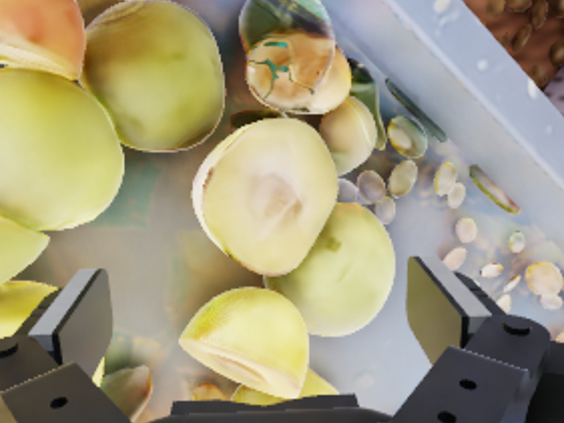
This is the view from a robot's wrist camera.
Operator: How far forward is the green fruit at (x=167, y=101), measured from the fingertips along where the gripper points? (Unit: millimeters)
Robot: about 30 millimeters
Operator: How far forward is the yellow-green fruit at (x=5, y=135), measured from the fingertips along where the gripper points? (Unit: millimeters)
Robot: about 15 millimeters
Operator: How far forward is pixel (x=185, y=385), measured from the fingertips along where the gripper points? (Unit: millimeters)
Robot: about 62 millimeters
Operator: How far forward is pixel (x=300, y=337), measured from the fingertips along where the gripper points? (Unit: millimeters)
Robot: about 25 millimeters
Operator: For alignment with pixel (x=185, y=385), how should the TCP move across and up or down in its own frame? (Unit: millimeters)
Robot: 32 millimeters to the left, then 79 millimeters down
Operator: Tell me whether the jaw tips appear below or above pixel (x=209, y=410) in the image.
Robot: above
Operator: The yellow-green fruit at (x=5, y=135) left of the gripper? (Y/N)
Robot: Y
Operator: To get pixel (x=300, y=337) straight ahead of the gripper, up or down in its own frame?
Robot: down
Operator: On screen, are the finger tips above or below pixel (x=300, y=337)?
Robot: above
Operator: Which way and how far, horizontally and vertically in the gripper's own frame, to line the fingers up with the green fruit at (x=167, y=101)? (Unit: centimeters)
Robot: 3.0 centimeters to the left, then 5.2 centimeters up
